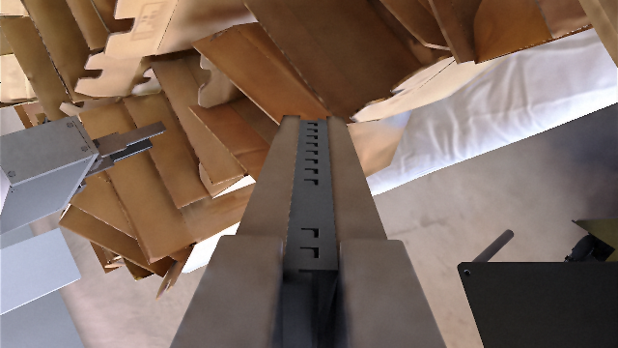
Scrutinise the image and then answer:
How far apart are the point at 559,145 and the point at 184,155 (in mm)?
805

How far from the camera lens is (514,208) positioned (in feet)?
3.661

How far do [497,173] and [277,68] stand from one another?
0.836 metres

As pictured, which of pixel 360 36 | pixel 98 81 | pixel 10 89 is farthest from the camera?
pixel 10 89

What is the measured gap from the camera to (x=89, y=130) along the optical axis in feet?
1.973

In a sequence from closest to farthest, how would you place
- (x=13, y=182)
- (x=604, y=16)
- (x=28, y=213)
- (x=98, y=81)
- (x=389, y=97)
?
(x=604, y=16)
(x=389, y=97)
(x=13, y=182)
(x=28, y=213)
(x=98, y=81)

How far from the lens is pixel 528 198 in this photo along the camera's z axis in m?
1.082

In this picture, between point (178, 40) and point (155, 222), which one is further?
point (155, 222)

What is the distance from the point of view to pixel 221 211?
0.662 m

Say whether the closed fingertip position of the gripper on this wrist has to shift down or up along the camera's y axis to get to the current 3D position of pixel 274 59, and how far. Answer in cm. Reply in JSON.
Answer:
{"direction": "up", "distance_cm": 11.0}

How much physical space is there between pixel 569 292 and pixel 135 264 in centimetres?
67.6

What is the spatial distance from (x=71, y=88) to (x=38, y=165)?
0.231 metres

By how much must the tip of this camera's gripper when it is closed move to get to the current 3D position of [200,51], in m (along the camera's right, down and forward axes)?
(-0.108, -0.115, 0.354)

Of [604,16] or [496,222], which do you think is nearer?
[604,16]

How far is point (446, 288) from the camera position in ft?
4.424

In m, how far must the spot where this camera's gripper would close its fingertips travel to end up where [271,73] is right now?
0.361

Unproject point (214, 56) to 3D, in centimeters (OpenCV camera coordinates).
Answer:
(-9.3, -11.5, 44.8)

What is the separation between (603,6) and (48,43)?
62.3cm

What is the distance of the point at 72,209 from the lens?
65.2 centimetres

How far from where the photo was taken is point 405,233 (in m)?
1.394

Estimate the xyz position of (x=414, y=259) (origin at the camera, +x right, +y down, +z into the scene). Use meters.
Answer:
(0.325, 0.263, 1.400)

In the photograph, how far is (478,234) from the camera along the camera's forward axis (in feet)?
3.978

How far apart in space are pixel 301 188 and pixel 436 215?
1284 mm

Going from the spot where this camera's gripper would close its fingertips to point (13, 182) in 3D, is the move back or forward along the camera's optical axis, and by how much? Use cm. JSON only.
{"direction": "forward", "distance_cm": 27.7}

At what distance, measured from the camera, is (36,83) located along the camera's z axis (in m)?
0.705

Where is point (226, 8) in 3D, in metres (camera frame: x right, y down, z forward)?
(-0.094, -0.189, 0.520)

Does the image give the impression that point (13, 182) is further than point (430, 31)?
Yes
